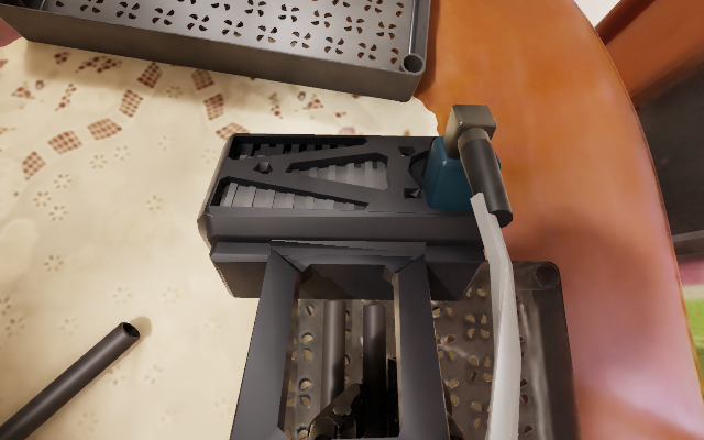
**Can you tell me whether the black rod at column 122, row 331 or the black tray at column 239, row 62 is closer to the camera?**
black rod

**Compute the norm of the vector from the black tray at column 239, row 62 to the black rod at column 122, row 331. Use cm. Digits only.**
18.2

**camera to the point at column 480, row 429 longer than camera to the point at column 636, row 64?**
nope

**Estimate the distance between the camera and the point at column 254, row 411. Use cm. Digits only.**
5.2

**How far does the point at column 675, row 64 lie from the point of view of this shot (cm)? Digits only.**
24.7

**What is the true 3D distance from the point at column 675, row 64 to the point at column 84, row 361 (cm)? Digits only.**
43.4

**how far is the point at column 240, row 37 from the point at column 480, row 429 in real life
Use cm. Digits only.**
30.9

